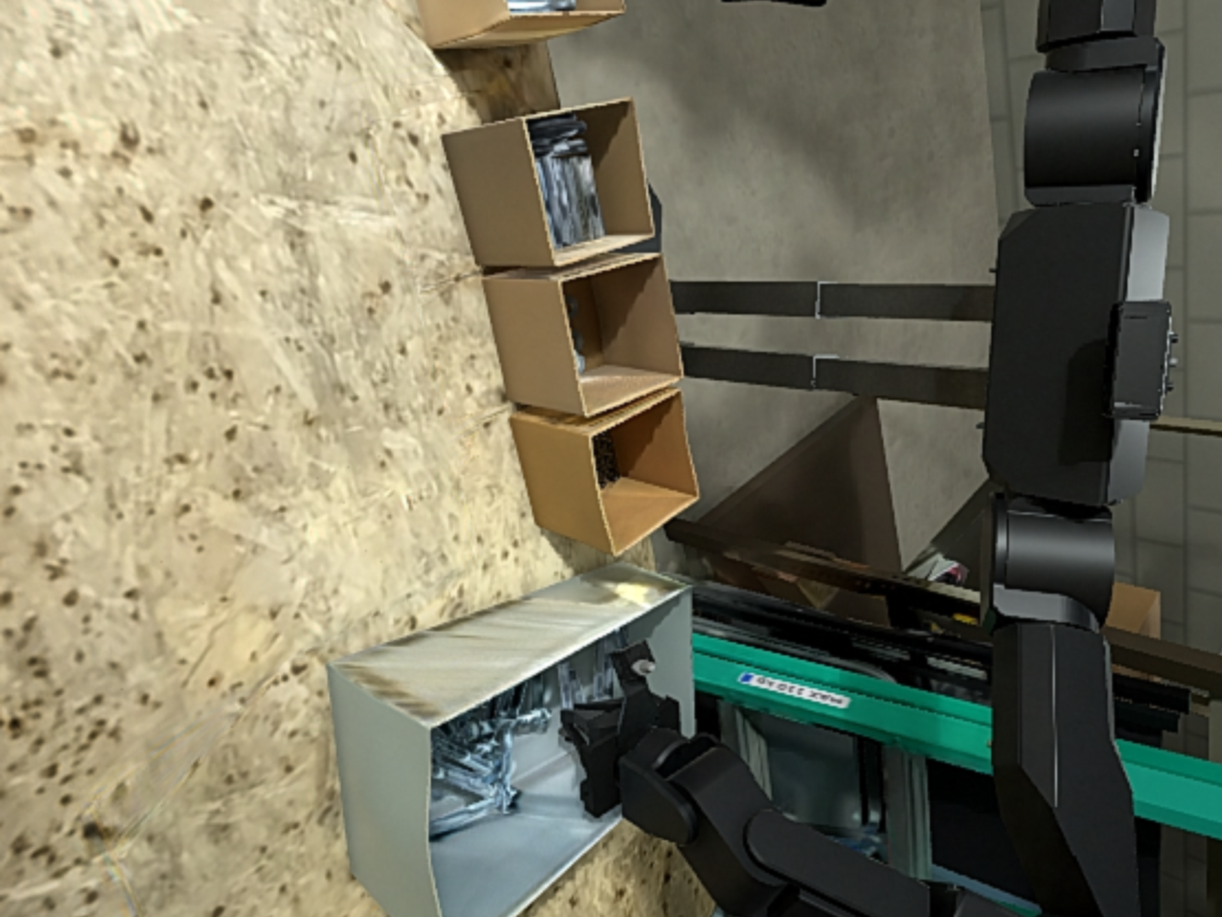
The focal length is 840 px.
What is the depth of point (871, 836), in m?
1.740
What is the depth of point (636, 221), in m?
0.697
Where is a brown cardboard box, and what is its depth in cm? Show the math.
Pixel: (521, 231)
Edges: (459, 207), (645, 170)
Size in the image = √((645 - 459)² + (207 - 170)²) = 190 px
Real size ≈ 15.1 cm
Depth = focal length · real size / size in the image = 840 · 15.1 / 190 = 66.8 cm
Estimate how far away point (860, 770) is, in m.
1.745
